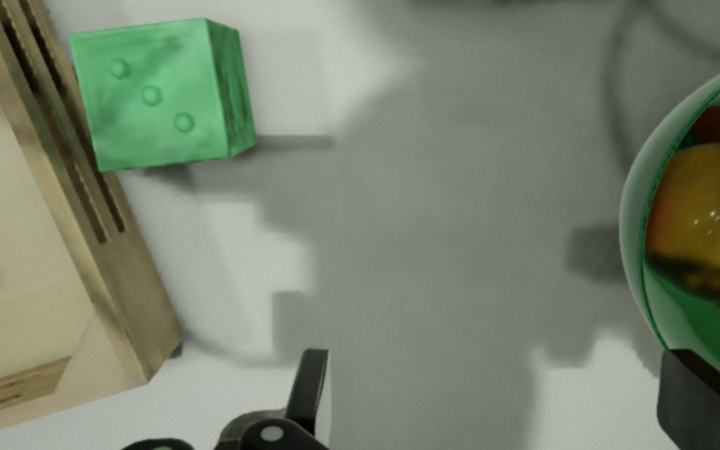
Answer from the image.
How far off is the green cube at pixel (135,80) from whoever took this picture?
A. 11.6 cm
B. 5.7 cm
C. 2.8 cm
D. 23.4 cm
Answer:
D
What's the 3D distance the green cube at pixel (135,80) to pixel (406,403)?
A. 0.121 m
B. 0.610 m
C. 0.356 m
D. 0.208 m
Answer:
D
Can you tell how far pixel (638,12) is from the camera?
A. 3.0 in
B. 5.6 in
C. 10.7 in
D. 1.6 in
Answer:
C
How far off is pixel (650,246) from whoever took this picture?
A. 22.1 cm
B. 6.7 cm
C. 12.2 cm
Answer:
A
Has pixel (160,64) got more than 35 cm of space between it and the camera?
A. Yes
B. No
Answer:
B
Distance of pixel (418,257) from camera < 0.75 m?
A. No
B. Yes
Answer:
B
